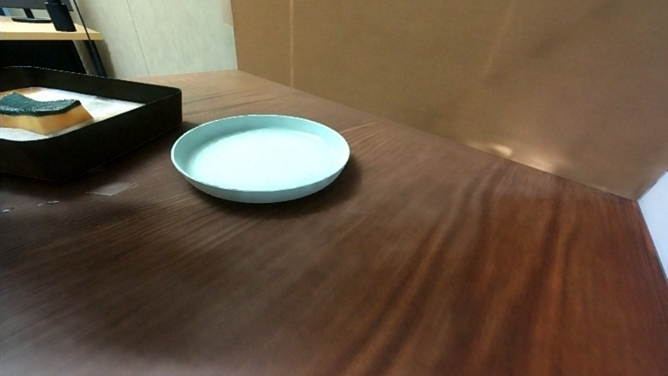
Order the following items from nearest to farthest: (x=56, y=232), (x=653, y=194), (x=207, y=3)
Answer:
(x=56, y=232), (x=653, y=194), (x=207, y=3)

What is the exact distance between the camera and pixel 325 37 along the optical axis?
47.4 cm

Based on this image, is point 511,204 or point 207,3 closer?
point 511,204

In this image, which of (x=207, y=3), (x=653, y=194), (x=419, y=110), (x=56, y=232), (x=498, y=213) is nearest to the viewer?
(x=56, y=232)

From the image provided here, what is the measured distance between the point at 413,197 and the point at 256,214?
0.156 m

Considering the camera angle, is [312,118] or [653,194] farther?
[312,118]

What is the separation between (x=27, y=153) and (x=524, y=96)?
512 millimetres

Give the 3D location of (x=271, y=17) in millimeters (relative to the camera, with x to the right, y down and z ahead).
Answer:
(-132, -360, 538)

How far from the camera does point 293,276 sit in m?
0.172

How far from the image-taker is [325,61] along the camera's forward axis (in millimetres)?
494

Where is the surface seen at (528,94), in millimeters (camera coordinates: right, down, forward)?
(246, -118, 321)

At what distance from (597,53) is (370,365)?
381 millimetres

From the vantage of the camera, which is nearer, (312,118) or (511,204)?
(511,204)

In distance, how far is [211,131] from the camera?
318 mm

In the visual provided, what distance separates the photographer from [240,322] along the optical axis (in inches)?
5.67

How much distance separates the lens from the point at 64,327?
134 mm

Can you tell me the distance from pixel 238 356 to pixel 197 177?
175 millimetres

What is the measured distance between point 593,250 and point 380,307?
20.7 centimetres

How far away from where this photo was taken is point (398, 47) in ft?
1.308

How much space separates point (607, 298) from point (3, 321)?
371 millimetres

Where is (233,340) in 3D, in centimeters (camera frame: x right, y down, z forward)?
(-5.4, 8.2, 13.6)

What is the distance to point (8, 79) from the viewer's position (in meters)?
0.355

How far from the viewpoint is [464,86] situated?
363mm
